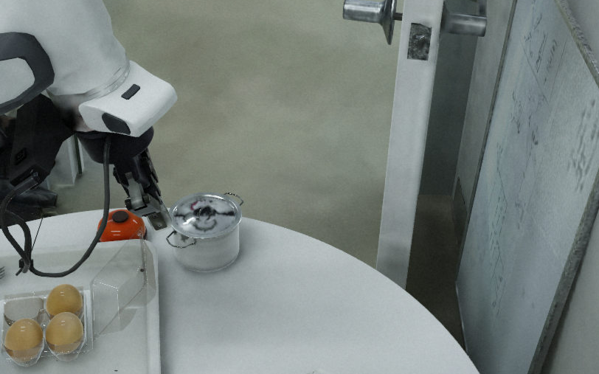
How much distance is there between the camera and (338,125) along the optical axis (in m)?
2.871

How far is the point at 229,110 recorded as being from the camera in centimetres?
291.7

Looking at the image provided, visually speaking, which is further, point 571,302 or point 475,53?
point 475,53

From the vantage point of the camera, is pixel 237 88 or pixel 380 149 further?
pixel 237 88

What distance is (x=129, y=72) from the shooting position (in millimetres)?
974

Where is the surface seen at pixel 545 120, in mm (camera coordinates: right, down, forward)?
(428, -116, 1664)

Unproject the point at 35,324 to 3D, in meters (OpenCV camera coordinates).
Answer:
(-0.310, 0.162, 1.146)

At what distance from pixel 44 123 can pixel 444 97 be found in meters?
1.565

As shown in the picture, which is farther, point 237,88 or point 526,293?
point 237,88

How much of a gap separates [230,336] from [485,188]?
0.994 meters

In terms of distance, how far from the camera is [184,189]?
8.568ft

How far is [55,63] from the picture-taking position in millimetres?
921

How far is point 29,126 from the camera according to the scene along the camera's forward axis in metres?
1.010

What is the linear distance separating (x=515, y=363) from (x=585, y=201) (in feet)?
1.430

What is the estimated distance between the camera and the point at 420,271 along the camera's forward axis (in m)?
2.385

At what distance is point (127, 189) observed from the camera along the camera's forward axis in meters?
1.062

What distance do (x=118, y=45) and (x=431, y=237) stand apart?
63.99 inches

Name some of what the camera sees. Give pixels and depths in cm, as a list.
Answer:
- steel stock pot (203, 260): 130.1 cm
- egg (26, 330): 113.6 cm
